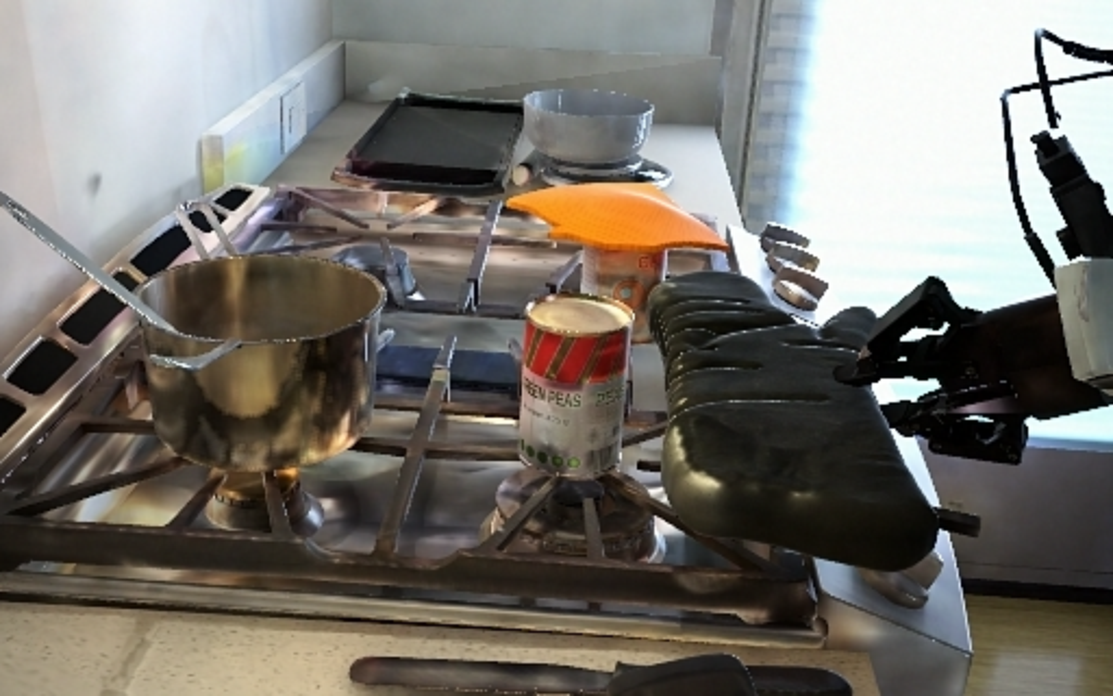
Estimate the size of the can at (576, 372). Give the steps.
True size ~ 13.1 cm
Edge pixels: (571, 480), (580, 294)
Apparent size = sqrt((580 - 571)**2 + (480 - 294)**2) = 186 px
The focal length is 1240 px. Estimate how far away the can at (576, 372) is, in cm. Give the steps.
Depth = focal length * true size / apparent size = 1240 * 13.1 / 186 = 87.3 cm
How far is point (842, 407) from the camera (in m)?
0.788
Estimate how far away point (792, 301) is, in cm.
126.0
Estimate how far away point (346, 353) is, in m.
0.824
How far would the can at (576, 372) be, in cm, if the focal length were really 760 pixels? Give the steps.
Depth = focal length * true size / apparent size = 760 * 13.1 / 186 = 53.5 cm
